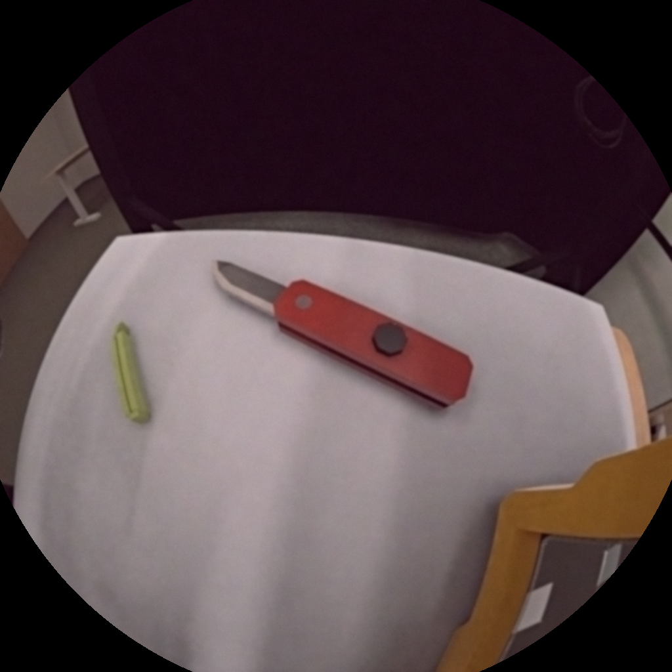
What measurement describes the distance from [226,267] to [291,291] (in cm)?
4.8

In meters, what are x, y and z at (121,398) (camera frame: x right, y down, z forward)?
(-0.105, 0.031, 0.089)

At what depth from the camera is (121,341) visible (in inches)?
4.10

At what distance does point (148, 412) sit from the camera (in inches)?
3.81

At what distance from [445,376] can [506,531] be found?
75mm

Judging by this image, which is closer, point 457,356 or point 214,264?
point 457,356

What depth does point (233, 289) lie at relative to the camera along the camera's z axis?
124mm

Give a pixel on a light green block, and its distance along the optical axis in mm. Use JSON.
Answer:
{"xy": [140, 415], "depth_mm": 89}

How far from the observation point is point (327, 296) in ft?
0.378

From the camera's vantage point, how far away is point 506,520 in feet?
0.218

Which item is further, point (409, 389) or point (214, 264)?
point (214, 264)

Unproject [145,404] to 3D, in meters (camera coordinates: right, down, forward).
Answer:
(-0.095, 0.034, 0.097)

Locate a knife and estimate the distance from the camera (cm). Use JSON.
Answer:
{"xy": [394, 359], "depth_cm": 10.0}

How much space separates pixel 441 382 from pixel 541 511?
6.7 cm

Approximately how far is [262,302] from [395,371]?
2.79 inches

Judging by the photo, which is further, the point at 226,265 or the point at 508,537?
the point at 226,265

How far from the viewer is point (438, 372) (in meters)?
0.098

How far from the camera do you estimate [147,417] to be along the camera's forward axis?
0.095 m

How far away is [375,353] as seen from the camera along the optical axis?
4.00 inches
